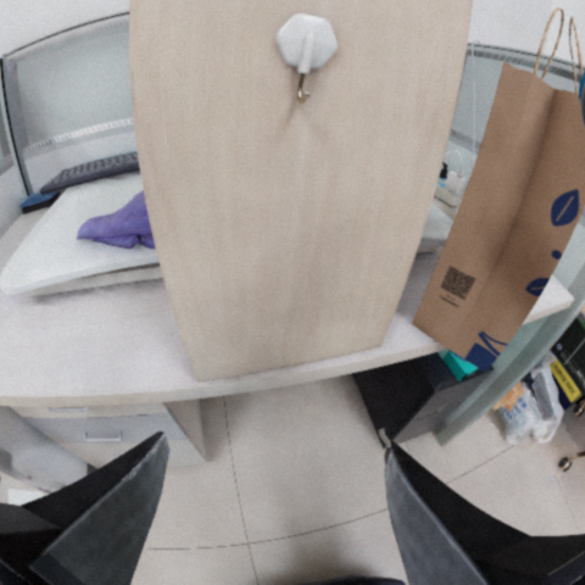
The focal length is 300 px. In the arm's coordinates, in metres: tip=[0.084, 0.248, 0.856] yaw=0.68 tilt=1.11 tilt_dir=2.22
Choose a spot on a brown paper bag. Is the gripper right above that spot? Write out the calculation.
Brown paper bag: at (519, 238)
Spot straight below the gripper: (277, 528)
Gap right in the image ≈ 0.208 m
Gap up in the image ≈ 0.164 m
Image right, in the arm's axes = (cos(yaw), sin(yaw)) = (cos(0.68), sin(0.68)) = (0.778, 0.629)
Image up, in the arm's axes = (-sin(yaw), cos(yaw)) = (-0.629, 0.778)
Move = gap right * image right + gap up * image up = 0.208 * (0.778, 0.629) + 0.164 * (-0.629, 0.778) = (0.059, 0.258) m
Goal = tip + move = (0.084, 0.248) + (0.059, 0.258) = (0.143, 0.506) m
Length of the move = sqrt(0.059^2 + 0.258^2) = 0.265 m
Lined up (within 0.02 m)? 0.265 >= 0.02, so no
